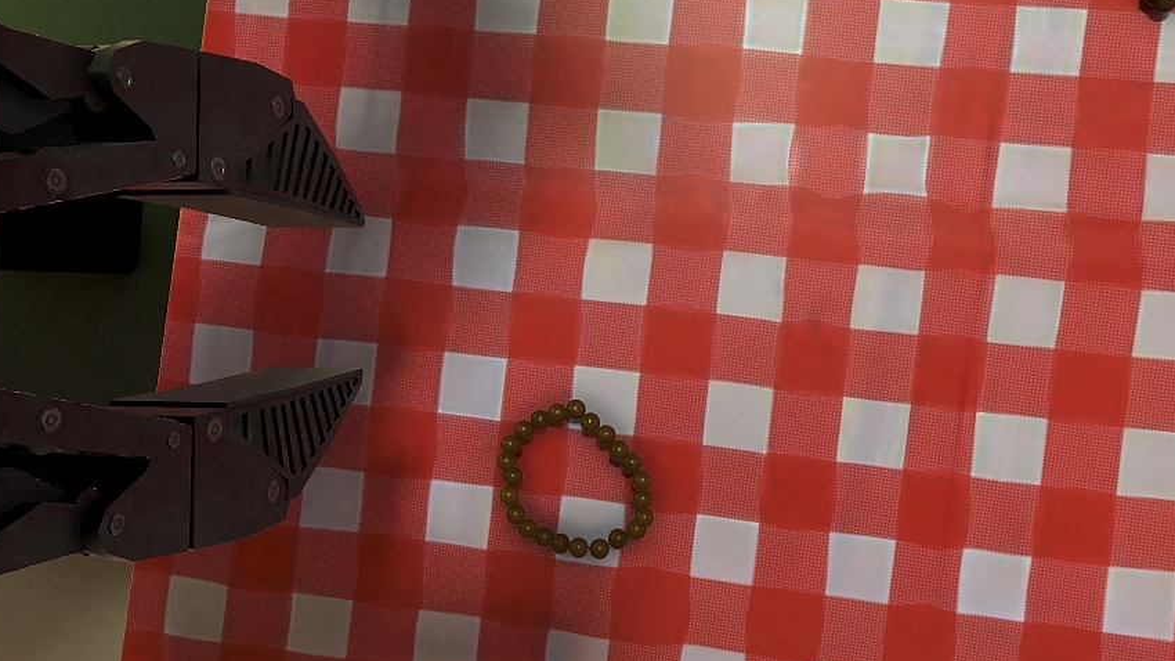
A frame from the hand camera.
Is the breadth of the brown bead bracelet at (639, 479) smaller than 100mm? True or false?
True
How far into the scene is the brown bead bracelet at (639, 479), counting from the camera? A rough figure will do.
0.27m
